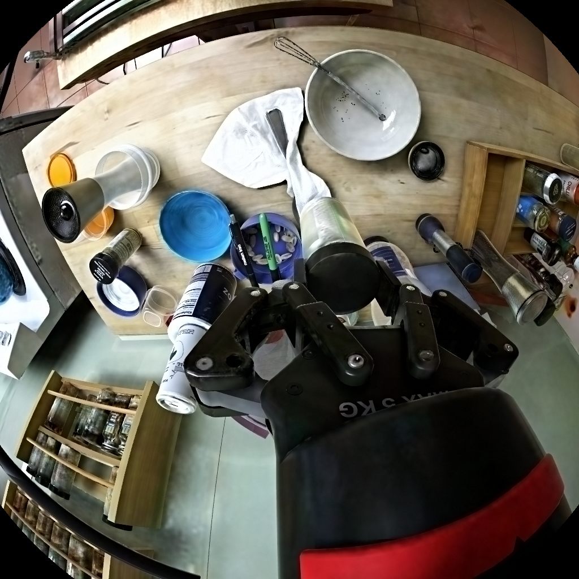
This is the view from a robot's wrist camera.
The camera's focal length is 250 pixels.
[request] Is the black lid jar at pixel (326, 218) nearer the camera than the dark blue silver cylinder at pixel (436, 236), or is it the reverse? Return JSON.
[reply] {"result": "black lid jar"}
[request] what is distance of the white cloth at pixel (242, 130) to the camera
Use m. Return JSON.
[reply] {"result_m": 0.279}
[request] From the camera, how far is pixel (410, 375), in m? Return JSON.
[reply] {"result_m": 0.074}
[request] How much distance separates the camera from pixel (395, 208), in m? Return JSON.
[reply] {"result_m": 0.356}
[request] I need the actual distance from pixel (109, 503) to the dark blue silver cylinder at pixel (436, 236), not the on-screen one. Use m. Return JSON.
[reply] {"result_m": 0.620}
[request] Does the camera see pixel (506, 165) from a shorter distance than pixel (109, 503)? Return JSON.
[reply] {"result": false}
[request] If you measured straight from the white cloth at pixel (242, 130) to the black lid jar at pixel (326, 218) with a ruler, what would you get, in m? Return JSON.
[reply] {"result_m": 0.209}
